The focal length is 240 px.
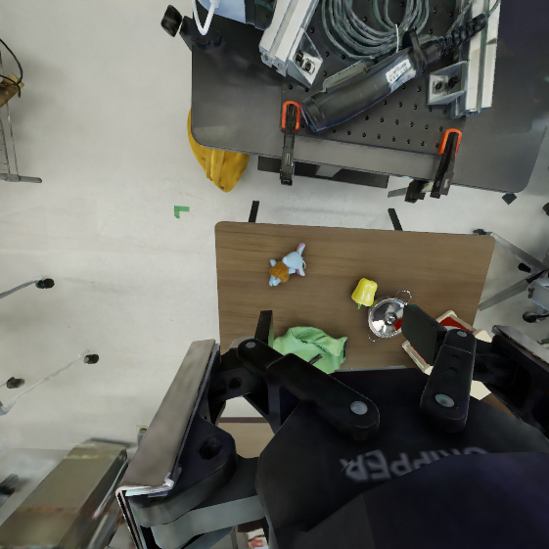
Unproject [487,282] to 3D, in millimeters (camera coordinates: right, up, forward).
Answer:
(1191, -43, 1168)

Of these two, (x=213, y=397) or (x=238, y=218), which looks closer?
(x=213, y=397)

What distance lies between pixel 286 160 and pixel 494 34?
0.336 m

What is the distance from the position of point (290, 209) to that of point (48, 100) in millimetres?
1098

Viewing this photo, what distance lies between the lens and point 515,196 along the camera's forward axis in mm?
1046

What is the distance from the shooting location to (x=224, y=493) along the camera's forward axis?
6.2cm

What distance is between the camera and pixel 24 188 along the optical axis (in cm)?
129.5

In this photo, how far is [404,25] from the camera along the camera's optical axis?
33.4 cm

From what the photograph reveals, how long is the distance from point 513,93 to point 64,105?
1.562 m

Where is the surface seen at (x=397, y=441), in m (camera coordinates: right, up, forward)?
(0.035, -0.046, 0.061)

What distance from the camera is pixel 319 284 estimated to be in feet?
1.801

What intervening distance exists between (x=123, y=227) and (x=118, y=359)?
29.74 inches

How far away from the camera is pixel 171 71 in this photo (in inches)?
43.16

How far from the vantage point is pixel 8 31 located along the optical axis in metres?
1.132

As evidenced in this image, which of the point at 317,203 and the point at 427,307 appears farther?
the point at 317,203

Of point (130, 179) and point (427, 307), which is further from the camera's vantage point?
point (130, 179)

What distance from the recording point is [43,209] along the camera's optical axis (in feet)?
4.311
